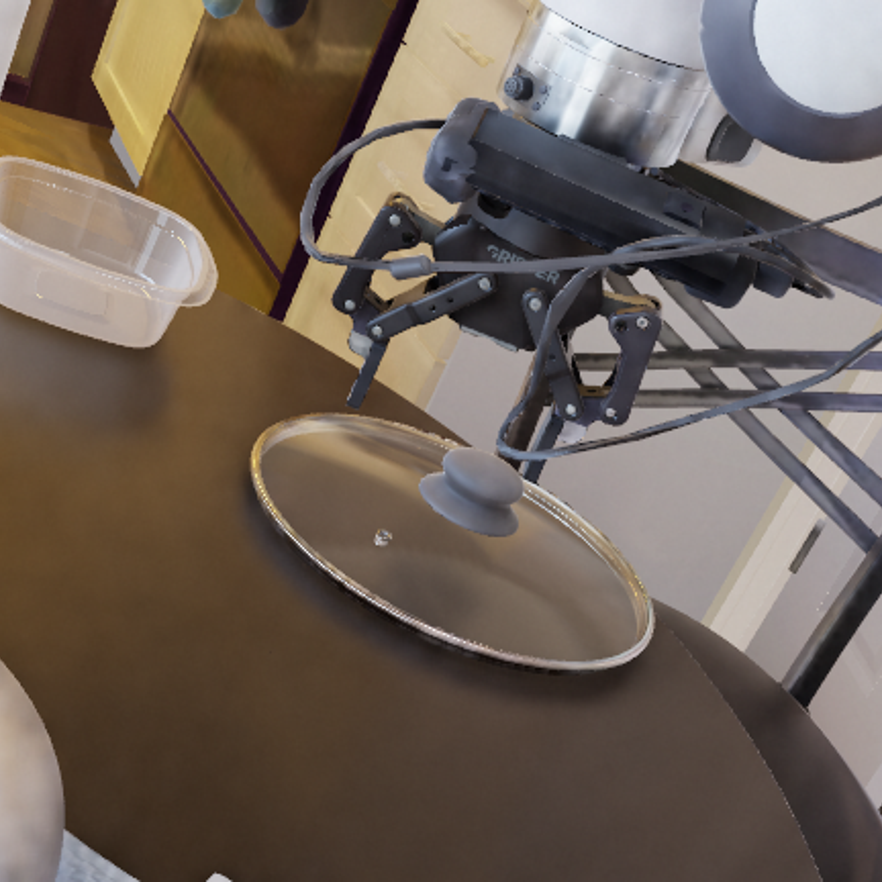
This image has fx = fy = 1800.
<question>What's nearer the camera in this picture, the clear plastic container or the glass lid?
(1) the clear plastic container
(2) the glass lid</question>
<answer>2</answer>
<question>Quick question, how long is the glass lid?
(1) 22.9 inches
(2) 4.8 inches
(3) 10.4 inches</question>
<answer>3</answer>
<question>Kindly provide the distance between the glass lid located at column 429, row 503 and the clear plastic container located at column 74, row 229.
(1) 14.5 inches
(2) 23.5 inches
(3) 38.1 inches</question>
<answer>1</answer>
